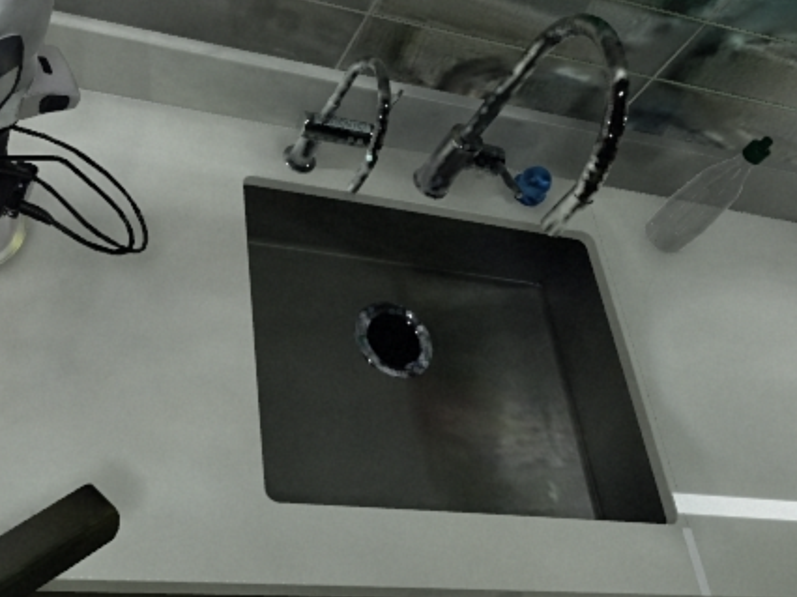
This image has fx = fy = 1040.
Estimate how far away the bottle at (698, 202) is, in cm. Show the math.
True size: about 21.8 cm
Opposite edges: (654, 247), (764, 136)
Size in pixels = sqrt((764 - 654)^2 + (247 - 136)^2) = 156 px
Depth = focal length * true size / size in pixels = 1040 * 21.8 / 156 = 145.3 cm
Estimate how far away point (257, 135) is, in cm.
131.9
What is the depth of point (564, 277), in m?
1.492
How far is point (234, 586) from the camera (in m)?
0.993
